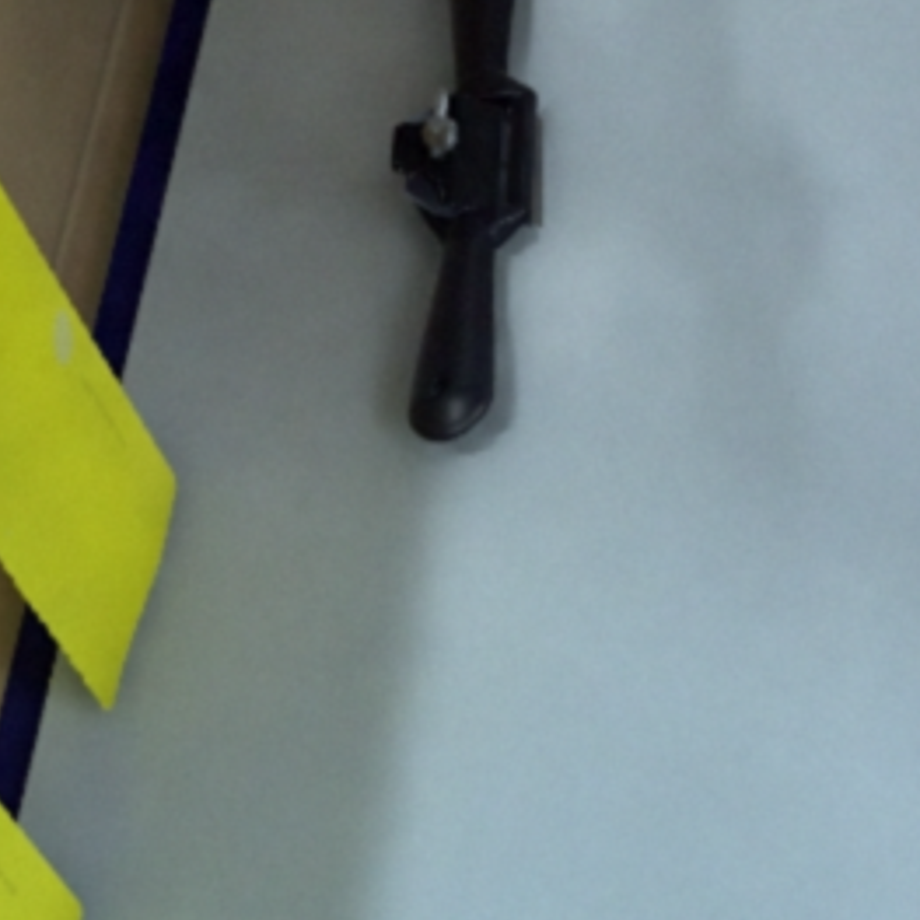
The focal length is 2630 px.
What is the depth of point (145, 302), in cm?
75.9
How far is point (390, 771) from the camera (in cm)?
66.0
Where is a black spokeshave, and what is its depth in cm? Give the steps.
Pixel: (473, 201)
Endpoints: (403, 178), (542, 178)
Apparent size = 542 − 403 = 139 px
True size ≈ 4.1 cm
Distance from the camera = focal length × true size ÷ apparent size = 2630 × 4.1 ÷ 139 = 77.6 cm
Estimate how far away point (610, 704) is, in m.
0.668
